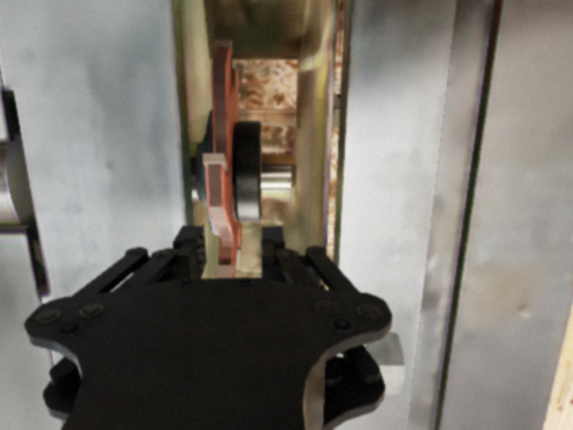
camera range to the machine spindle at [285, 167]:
0.268 m
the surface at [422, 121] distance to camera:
0.224 m
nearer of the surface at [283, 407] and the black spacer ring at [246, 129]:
the surface at [283, 407]
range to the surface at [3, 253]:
0.236 m
